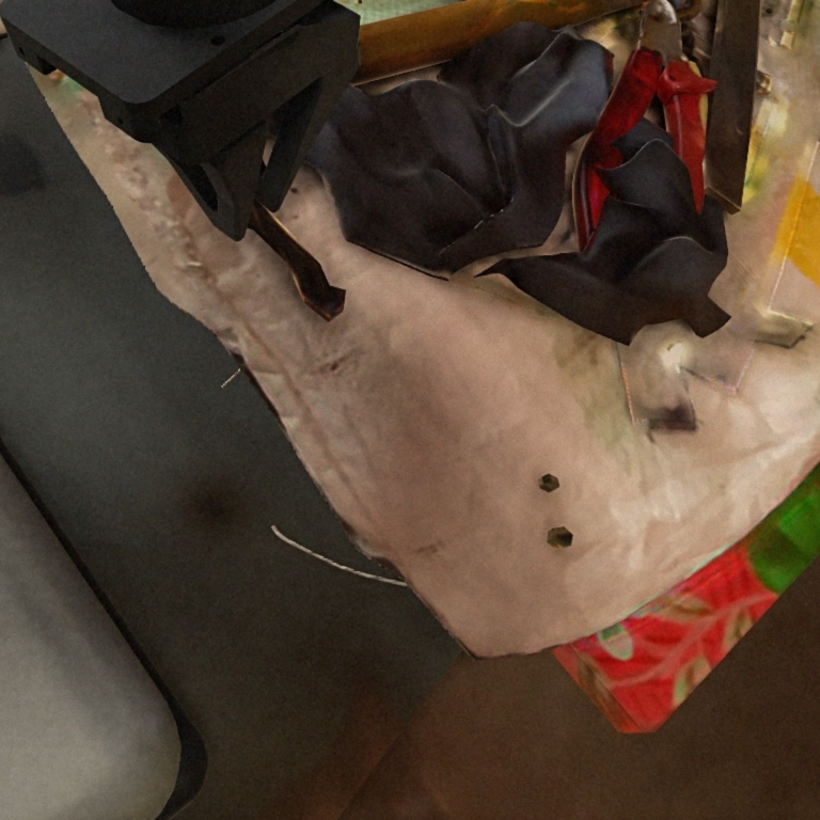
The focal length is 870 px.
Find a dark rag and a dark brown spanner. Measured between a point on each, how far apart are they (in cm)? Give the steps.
Dark rag: at (523, 95), depth ≈ 37.6 cm
Dark brown spanner: at (295, 258), depth ≈ 32.6 cm
Difference across the image ≈ 12.6 cm
Depth difference = 37.6 - 32.6 = 5.0 cm
Distance = √(difference across the image² + depth difference²) = √(12.6² + 5.0²) = 13.6 cm
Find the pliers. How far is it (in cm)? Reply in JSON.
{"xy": [657, 25], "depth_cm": 39.9}
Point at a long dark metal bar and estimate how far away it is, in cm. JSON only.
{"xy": [743, 57], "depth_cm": 40.4}
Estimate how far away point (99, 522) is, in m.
0.602
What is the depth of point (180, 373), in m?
0.650
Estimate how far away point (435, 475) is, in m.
0.320
